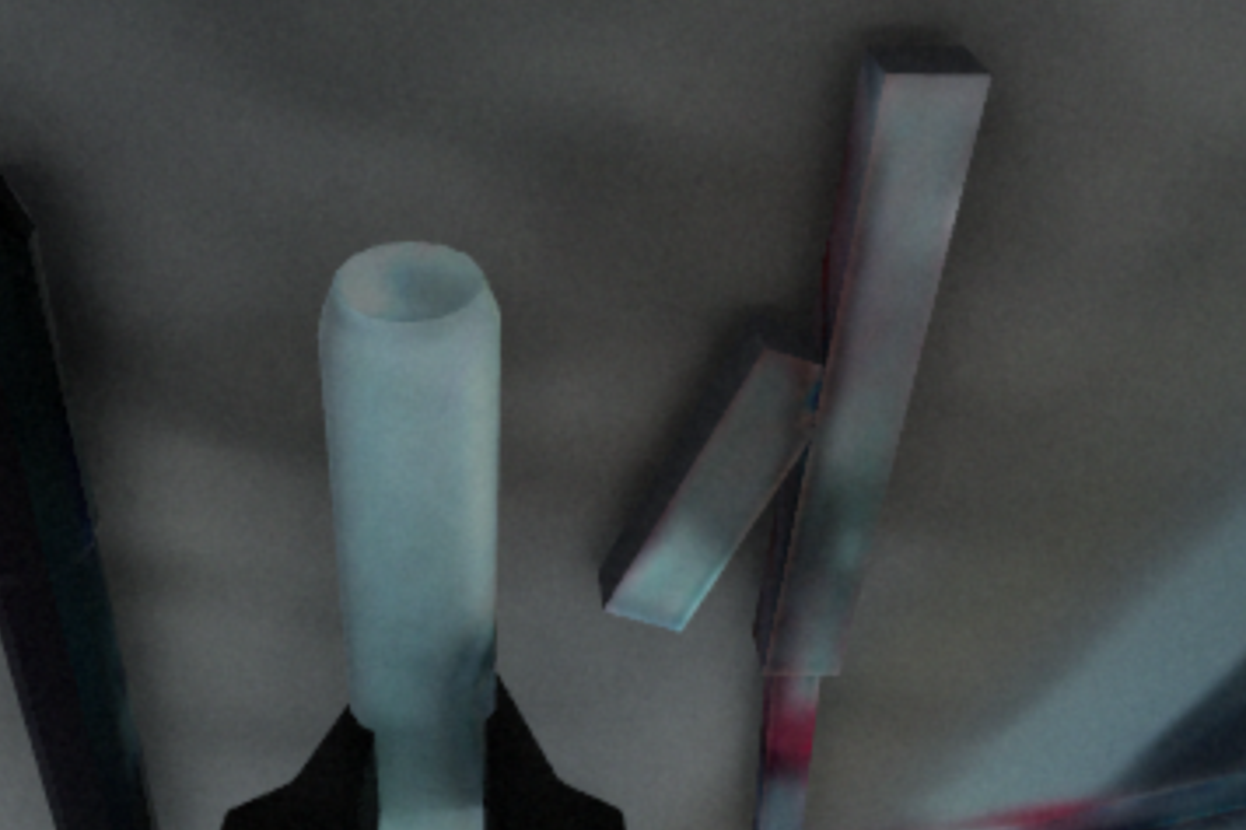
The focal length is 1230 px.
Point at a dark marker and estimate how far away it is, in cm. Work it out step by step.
Pixel: (78, 723)
Endpoints: (31, 748), (135, 718)
Size in pixels = sqrt((135 - 31)**2 + (748 - 718)**2) = 108 px
Physical size ~ 1.5 cm
Distance = focal length * physical size / size in pixels = 1230 * 1.5 / 108 = 17.1 cm
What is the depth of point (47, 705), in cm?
17.0
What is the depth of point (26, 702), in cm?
17.2
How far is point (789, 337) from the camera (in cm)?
15.1
